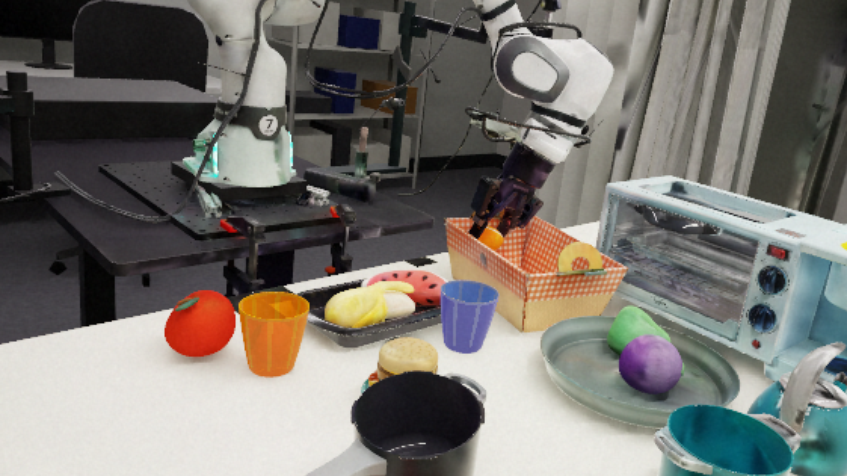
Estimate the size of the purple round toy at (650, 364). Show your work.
Physical size ≈ 7.4 cm
Endpoints: (628, 343), (673, 387)
Apparent size = √((673 - 628)² + (387 - 343)²) = 63 px
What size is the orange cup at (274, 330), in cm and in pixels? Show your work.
Physical size ≈ 10.2 cm
Endpoints: (274, 292), (274, 377)
Apparent size = 377 - 292 = 85 px
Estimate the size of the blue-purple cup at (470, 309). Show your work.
Physical size ≈ 10.1 cm
Endpoints: (470, 279), (470, 353)
Apparent size = 353 - 279 = 74 px
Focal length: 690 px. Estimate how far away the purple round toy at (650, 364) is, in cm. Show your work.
Depth = focal length · physical size / apparent size = 690 · 7.4 / 63 = 81.0 cm
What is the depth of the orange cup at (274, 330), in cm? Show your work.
Depth = focal length · physical size / apparent size = 690 · 10.2 / 85 = 82.8 cm
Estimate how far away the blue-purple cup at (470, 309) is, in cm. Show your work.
Depth = focal length · physical size / apparent size = 690 · 10.1 / 74 = 94.2 cm
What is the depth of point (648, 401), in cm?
83.4
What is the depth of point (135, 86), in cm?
184.5
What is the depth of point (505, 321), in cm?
102.2
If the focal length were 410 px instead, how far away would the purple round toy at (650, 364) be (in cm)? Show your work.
Depth = focal length · physical size / apparent size = 410 · 7.4 / 63 = 48.2 cm
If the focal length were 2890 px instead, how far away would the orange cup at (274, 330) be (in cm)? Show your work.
Depth = focal length · physical size / apparent size = 2890 · 10.2 / 85 = 346.8 cm
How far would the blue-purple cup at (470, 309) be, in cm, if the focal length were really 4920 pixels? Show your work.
Depth = focal length · physical size / apparent size = 4920 · 10.1 / 74 = 671.5 cm
